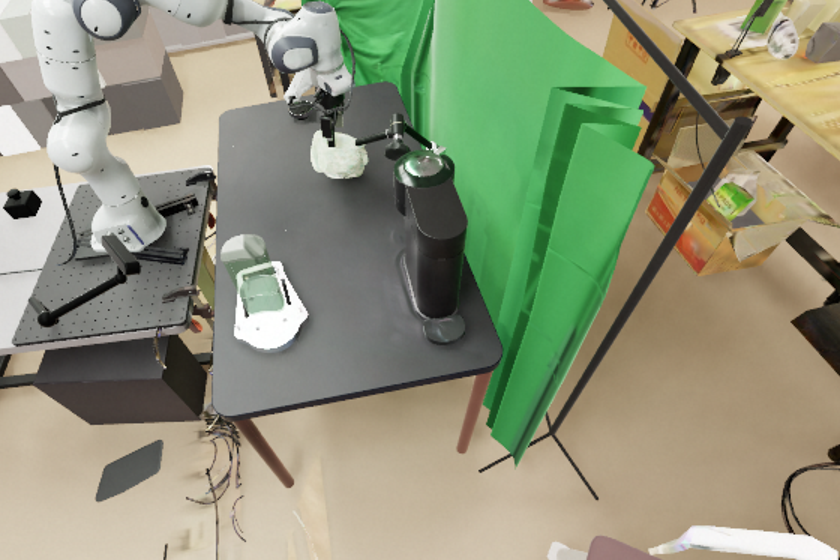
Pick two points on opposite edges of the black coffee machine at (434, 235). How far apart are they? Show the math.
True size ~ 44.4 cm
Opposite edges: (422, 150), (450, 343)
Size in pixels = sqrt((450 - 422)**2 + (343 - 150)**2) = 195 px
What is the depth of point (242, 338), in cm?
117.1
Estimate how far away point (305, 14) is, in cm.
107.1
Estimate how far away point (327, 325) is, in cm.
119.7
